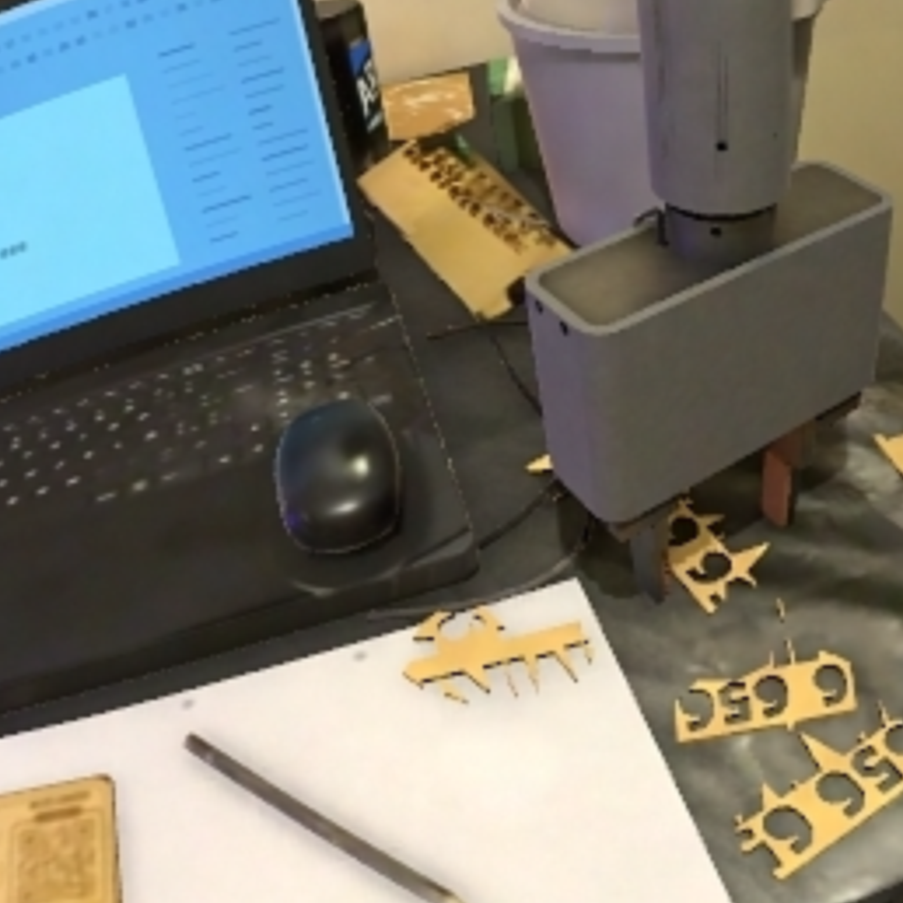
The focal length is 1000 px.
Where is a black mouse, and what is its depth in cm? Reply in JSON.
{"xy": [320, 505], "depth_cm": 42.0}
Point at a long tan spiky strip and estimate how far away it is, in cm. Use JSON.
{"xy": [456, 656], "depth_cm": 40.9}
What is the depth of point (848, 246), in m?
0.325
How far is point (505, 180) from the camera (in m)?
0.727
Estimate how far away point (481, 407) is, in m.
0.533
